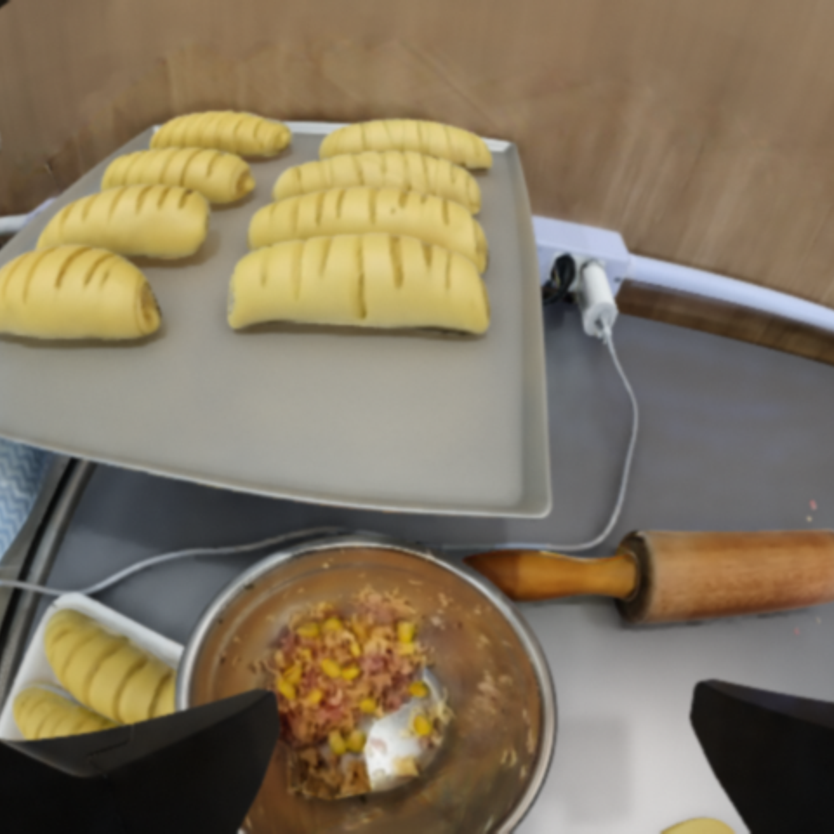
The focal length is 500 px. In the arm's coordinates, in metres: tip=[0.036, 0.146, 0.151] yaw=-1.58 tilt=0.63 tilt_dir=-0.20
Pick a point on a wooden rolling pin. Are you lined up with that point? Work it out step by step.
Wooden rolling pin: at (791, 569)
Going straight down, the gripper lands at: (420, 748)
Offset right in the image ≈ 0.245 m
Offset up in the image ≈ 0.089 m
Image right, in the arm's axes = (cos(yaw), sin(yaw)) = (cos(-1.58), sin(-1.58)) = (-0.009, -1.000)
Image up, in the arm's axes = (-sin(yaw), cos(yaw)) = (1.000, -0.009)
Move = offset right × image right + offset up × image up = 0.245 × (-0.009, -1.000) + 0.089 × (1.000, -0.009) = (0.087, -0.246) m
Goal = tip + move = (0.036, 0.146) + (0.087, -0.246) = (0.123, -0.100) m
Distance to move = √(0.087² + (-0.246)²) = 0.261 m
Lined up (within 0.02 m)? 0.261 ≥ 0.02, so no
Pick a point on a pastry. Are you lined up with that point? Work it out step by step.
Pastry: at (167, 214)
Going straight down, the gripper lands at: (420, 748)
Offset right in the image ≈ -0.169 m
Offset up in the image ≈ 0.233 m
Image right, in the arm's axes = (cos(yaw), sin(yaw)) = (cos(-1.58), sin(-1.58)) = (-0.009, -1.000)
Image up, in the arm's axes = (-sin(yaw), cos(yaw)) = (1.000, -0.009)
Move = offset right × image right + offset up × image up = -0.169 × (-0.009, -1.000) + 0.233 × (1.000, -0.009) = (0.235, 0.167) m
Goal = tip + move = (0.036, 0.146) + (0.235, 0.167) = (0.271, 0.313) m
Distance to move = √(0.235² + 0.167²) = 0.288 m
Lined up (within 0.02 m)? 0.288 ≥ 0.02, so no
